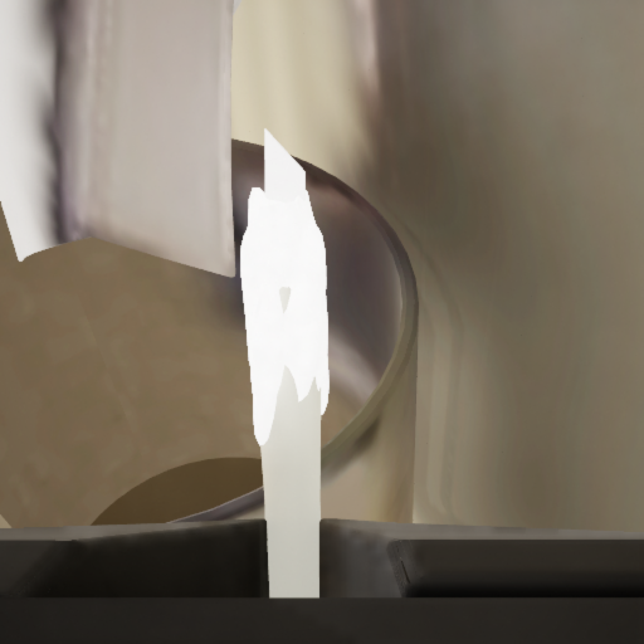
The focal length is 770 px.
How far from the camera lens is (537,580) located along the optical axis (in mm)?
29

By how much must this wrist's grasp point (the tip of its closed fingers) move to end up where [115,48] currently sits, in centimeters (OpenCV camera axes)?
(-2.6, -7.3, 0.6)

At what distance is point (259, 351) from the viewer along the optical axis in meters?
0.09

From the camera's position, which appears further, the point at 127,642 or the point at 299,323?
the point at 299,323

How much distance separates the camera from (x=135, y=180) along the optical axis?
4.61 inches

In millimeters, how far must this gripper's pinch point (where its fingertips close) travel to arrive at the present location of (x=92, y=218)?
64

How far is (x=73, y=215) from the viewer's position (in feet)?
0.42

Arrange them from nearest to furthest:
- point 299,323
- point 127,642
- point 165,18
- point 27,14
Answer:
point 127,642 → point 299,323 → point 165,18 → point 27,14

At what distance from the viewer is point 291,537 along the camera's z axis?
0.322 ft

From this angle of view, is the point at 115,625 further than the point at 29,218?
No

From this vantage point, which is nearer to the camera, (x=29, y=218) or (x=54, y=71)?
(x=54, y=71)

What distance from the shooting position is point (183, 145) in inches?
4.31

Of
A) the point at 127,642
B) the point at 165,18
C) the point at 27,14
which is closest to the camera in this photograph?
the point at 127,642

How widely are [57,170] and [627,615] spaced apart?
0.12m

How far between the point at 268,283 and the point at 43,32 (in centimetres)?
6.9

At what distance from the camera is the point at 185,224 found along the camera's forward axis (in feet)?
0.38

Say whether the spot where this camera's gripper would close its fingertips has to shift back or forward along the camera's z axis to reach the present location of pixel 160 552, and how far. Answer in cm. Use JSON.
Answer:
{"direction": "back", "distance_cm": 6.0}

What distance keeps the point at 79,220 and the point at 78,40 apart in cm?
2.8

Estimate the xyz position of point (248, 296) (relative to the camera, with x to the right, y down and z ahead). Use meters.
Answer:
(-0.008, -0.003, 0.084)

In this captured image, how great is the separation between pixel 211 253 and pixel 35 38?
47 mm

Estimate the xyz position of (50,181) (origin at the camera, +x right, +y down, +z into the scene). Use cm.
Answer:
(-4.6, -2.4, 13.1)

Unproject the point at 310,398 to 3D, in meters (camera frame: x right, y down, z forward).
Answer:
(-0.001, 0.009, 0.089)

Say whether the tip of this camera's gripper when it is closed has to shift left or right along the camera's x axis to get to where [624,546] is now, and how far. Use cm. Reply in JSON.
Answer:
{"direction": "right", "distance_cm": 1.6}

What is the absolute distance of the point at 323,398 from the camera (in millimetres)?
94

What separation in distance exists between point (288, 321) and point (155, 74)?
0.154 feet

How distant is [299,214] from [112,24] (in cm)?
5.2

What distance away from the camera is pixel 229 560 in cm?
6.9
